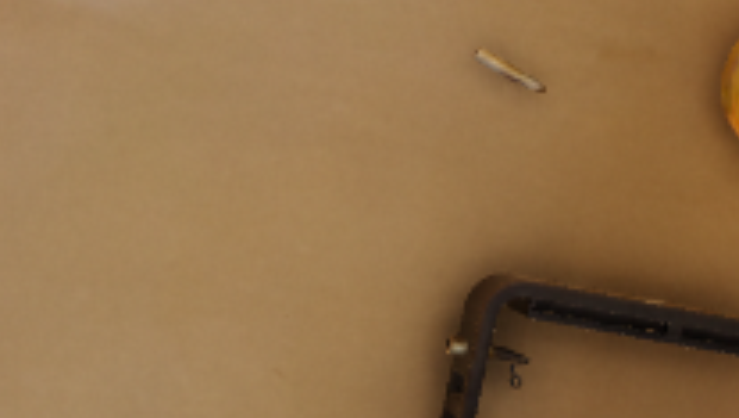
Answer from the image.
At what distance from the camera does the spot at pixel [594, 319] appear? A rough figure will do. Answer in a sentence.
The depth of the spot at pixel [594, 319] is 34 cm.
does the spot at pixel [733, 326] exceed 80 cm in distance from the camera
No.
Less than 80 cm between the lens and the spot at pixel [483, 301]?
Yes.
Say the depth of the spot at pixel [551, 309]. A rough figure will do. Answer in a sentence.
From the viewpoint of this photo, the spot at pixel [551, 309] is 34 cm away.
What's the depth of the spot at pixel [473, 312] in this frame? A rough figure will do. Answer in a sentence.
The scene depth at the spot at pixel [473, 312] is 34 cm.
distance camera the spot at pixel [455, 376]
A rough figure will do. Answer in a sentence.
Measured from the camera, the spot at pixel [455, 376] is 35 cm away.
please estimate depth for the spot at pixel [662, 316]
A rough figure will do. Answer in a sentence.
The scene depth at the spot at pixel [662, 316] is 34 cm.
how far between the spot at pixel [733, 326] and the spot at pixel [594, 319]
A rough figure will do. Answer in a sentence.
distance from the spot at pixel [733, 326] to the spot at pixel [594, 319] is roughly 4 cm
